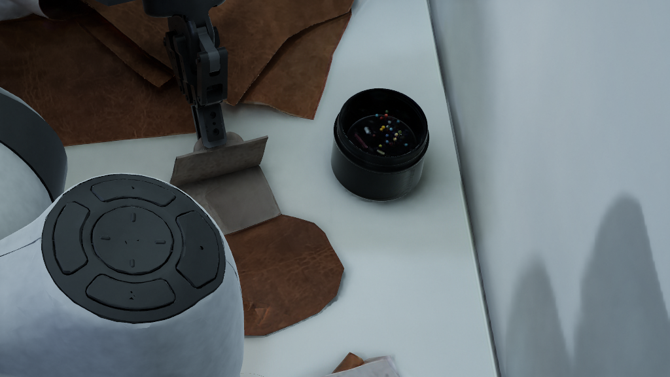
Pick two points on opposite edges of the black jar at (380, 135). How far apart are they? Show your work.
True size ~ 10.7 cm
Endpoints: (365, 198), (392, 89)
Size in the image = sqrt((392 - 365)**2 + (198 - 89)**2) = 112 px
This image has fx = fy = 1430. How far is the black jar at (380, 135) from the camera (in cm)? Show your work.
Distance from the camera = focal length * true size / size in the image = 1430 * 10.7 / 112 = 136.6 cm
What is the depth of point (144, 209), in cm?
56.0
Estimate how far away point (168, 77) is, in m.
1.414
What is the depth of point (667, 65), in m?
0.816
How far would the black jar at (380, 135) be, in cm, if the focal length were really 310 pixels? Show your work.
Distance from the camera = focal length * true size / size in the image = 310 * 10.7 / 112 = 29.6 cm
